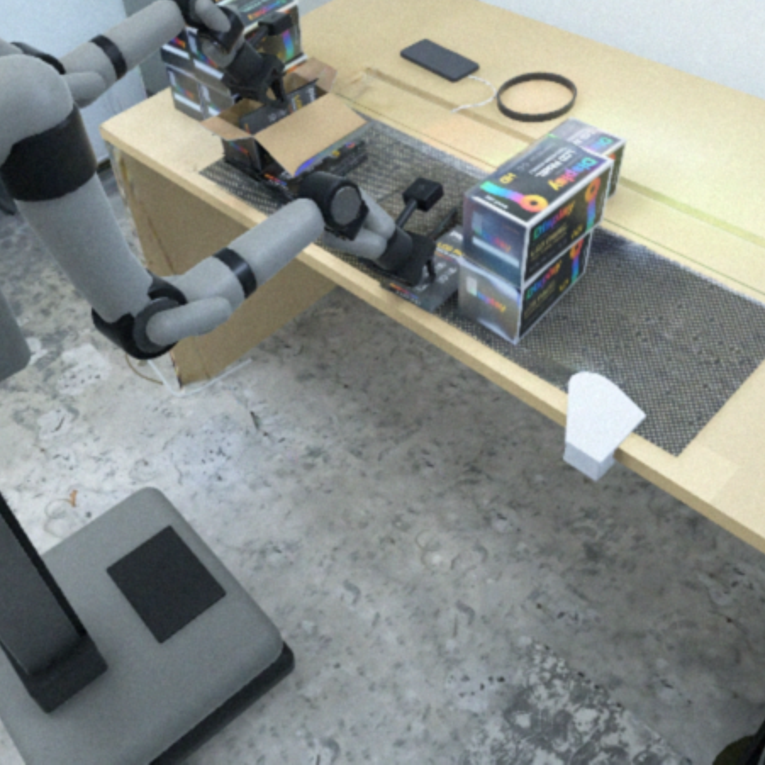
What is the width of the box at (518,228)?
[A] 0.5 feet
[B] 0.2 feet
A
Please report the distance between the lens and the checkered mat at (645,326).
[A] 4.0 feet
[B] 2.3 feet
A
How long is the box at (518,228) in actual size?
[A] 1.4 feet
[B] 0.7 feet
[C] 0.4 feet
B
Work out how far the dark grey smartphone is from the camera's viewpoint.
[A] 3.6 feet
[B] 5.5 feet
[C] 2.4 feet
B
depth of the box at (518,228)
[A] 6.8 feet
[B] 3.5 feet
B
